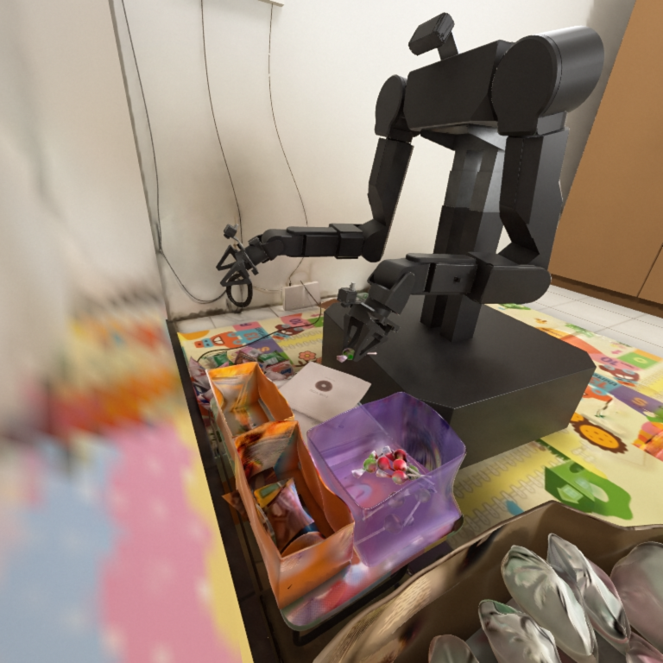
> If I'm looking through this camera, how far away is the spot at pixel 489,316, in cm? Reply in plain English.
The z-distance from the camera to the spot at pixel 489,316 is 112.0 centimetres.
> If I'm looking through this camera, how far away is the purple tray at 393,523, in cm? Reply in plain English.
The z-distance from the camera to the purple tray at 393,523 is 43.0 centimetres.
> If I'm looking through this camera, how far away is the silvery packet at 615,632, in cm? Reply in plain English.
The z-distance from the camera to the silvery packet at 615,632 is 37.2 centimetres.
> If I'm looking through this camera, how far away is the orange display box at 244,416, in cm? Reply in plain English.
The z-distance from the camera to the orange display box at 244,416 is 67.7 centimetres.
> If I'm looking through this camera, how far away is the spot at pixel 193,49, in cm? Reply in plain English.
The z-distance from the camera to the spot at pixel 193,49 is 115.6 centimetres.
